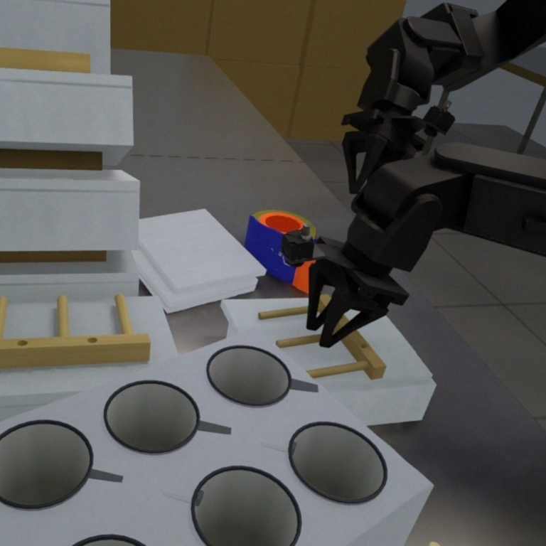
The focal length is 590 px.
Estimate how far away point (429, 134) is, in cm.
71.8
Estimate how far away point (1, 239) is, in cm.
52.7
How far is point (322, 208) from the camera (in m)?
1.15
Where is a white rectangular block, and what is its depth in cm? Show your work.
Pixel: (97, 201)
Opposite edges: (22, 149), (22, 250)
Apparent span = 250 - 149 = 101 px
Actual span ~ 9.5 cm
Distance from the camera = focal length * actual span / apparent span = 590 * 9.5 / 101 = 55.5 cm
